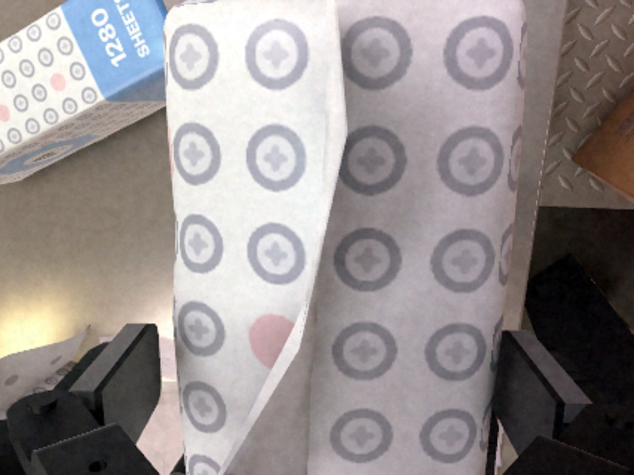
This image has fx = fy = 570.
distance from camera to pixel <109, 388> - 112 mm
true distance pixel <581, 367> to pixel <489, 80> - 916 mm
Euclidean distance pixel <627, 259> to pixel <398, 52> - 1367 mm
pixel <489, 80> vs pixel <581, 367> closest - pixel <489, 80>
pixel <627, 259> camera range - 1302 mm
camera depth of pixel <365, 253> - 125 mm
camera range gap pixel <584, 321> over pixel <398, 52> - 911 mm
